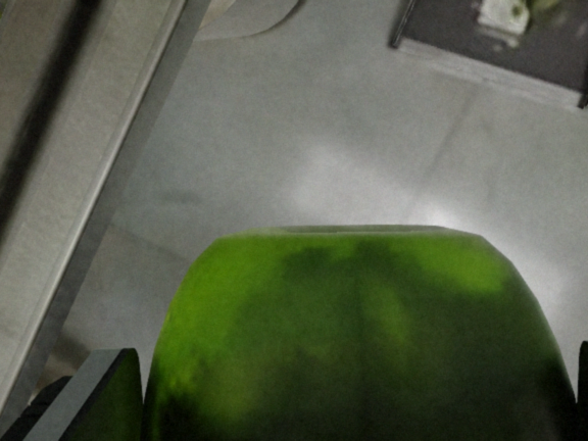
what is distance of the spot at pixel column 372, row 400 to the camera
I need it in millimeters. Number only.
127
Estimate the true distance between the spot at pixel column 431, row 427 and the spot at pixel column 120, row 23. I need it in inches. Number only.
8.4
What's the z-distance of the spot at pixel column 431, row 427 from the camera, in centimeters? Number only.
12.3
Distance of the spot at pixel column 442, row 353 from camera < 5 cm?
no
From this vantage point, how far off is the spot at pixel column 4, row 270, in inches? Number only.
12.5
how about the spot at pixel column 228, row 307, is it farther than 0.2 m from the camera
no
